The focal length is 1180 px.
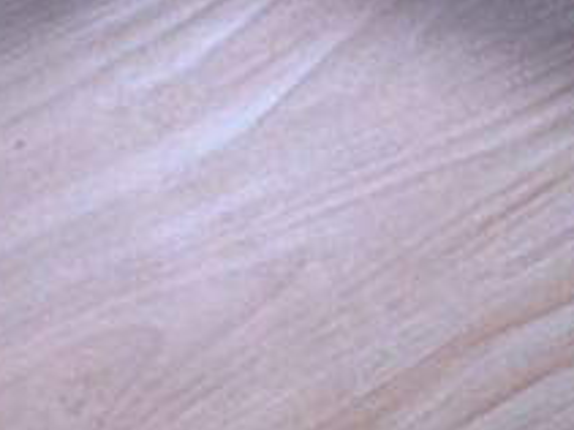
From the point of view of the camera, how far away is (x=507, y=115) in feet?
1.009

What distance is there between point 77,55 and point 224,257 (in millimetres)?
68

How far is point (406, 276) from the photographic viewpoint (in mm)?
286

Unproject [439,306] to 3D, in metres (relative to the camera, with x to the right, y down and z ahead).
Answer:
(0.035, 0.021, 0.283)

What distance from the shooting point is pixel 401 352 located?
0.278 metres

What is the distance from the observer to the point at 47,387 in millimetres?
266

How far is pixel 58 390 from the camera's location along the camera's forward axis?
0.873 ft

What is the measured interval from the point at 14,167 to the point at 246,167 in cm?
5.8

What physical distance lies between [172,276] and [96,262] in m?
0.019

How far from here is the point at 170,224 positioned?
286 mm

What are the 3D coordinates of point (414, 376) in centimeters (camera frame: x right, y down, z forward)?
(2.9, 3.7, 27.6)

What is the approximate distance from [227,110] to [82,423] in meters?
0.088

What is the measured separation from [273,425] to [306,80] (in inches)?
3.59

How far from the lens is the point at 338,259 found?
28.6 cm

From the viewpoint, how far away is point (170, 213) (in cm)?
28.7

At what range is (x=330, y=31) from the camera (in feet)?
1.030

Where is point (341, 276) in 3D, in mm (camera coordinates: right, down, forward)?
(13, 14, 284)
